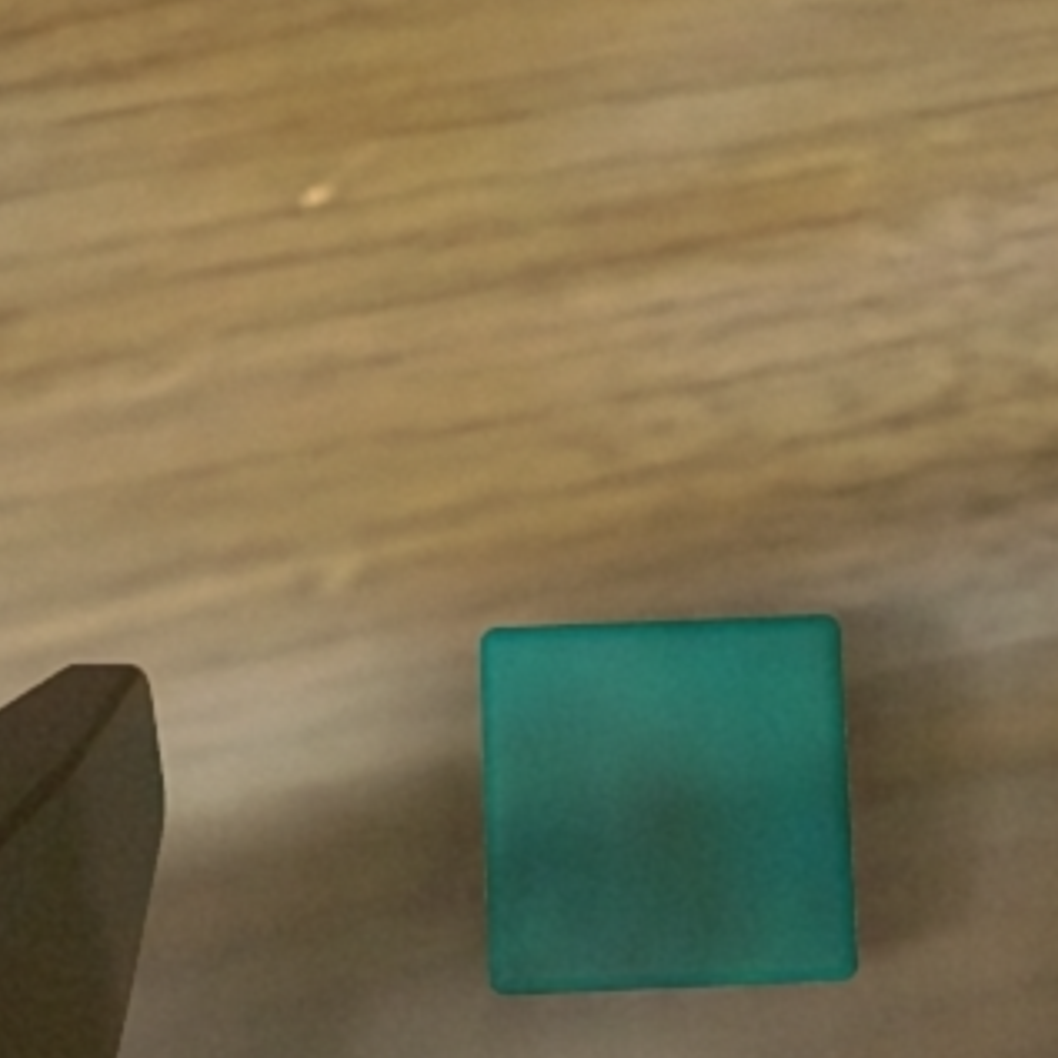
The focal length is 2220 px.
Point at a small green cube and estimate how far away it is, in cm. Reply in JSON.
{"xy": [665, 759], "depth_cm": 15.2}
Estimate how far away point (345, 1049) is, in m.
0.173
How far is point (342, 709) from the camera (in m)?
0.177
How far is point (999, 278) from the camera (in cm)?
18.4
